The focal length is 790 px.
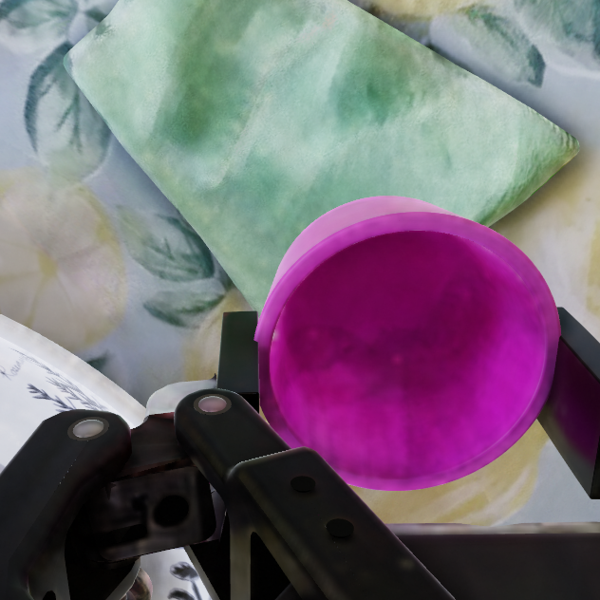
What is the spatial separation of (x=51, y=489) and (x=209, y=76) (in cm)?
19.1

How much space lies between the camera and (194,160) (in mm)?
272

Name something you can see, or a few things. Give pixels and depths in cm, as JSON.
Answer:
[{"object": "pink container", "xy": [401, 400], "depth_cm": 18.4}, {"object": "green cloth", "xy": [296, 127], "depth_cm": 26.6}]

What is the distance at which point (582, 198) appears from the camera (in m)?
0.28

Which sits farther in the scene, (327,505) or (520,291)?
(520,291)

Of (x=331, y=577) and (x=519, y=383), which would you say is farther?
(x=519, y=383)

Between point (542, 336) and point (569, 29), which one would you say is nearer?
point (542, 336)

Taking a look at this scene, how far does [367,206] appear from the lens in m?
0.16

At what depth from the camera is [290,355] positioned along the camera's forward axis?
0.18 m

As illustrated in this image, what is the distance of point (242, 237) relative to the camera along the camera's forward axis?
0.919ft

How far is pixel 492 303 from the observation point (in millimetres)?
174

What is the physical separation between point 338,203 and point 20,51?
4.92 inches

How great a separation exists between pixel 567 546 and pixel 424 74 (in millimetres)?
196

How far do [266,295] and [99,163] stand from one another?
0.08 m

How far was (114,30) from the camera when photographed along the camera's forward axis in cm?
26.0

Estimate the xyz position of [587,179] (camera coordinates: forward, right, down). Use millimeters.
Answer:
(282, 101, -43)

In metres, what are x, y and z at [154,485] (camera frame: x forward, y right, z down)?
(0.115, -0.021, 0.027)

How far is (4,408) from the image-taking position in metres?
0.31
